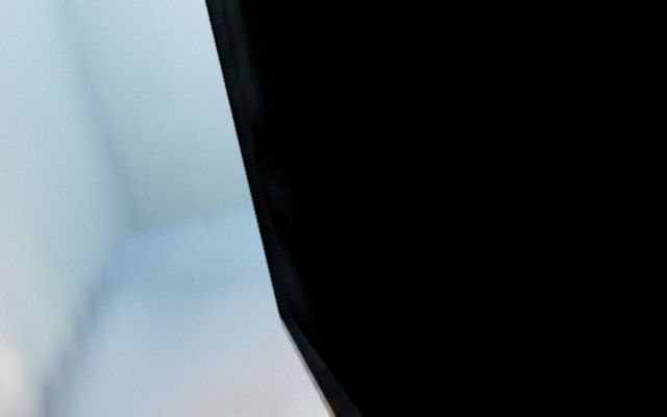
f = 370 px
### I need to know which is nearer the camera, the spot at 330,91 or the spot at 477,146.
spot at 477,146

### Looking at this photo, what's the depth of the spot at 452,112? Give it in metres. Digits only.
0.667

### depth of the spot at 302,46
Give it in metres. Digits only.
1.189

### Would the spot at 335,83 be farther from the viewpoint than the spot at 398,113? Return a boolean.
true

### is the spot at 348,296 further away than 3 meters from cam
Return a boolean.
false

